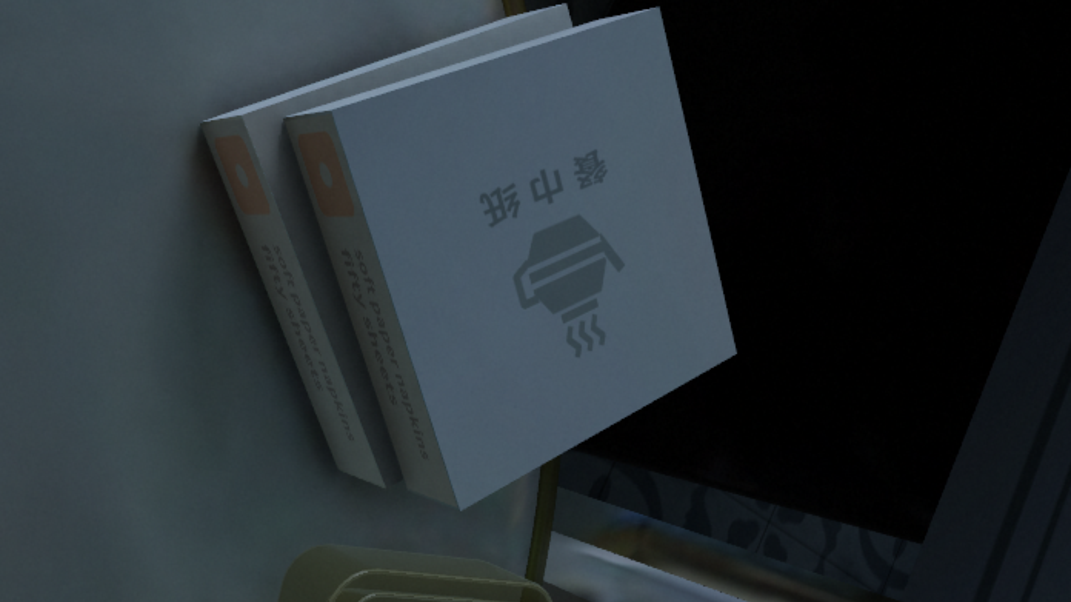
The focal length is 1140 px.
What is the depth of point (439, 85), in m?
0.312
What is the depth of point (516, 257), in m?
0.334
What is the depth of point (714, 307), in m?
0.385
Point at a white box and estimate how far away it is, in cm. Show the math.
Location: (523, 334)
Edges: (470, 60), (587, 438)
Size in pixels = √((587 − 470)² + (438 − 60)²) = 396 px
Real size ≈ 11.9 cm
Depth = focal length × real size / size in pixels = 1140 × 11.9 / 396 = 34.3 cm
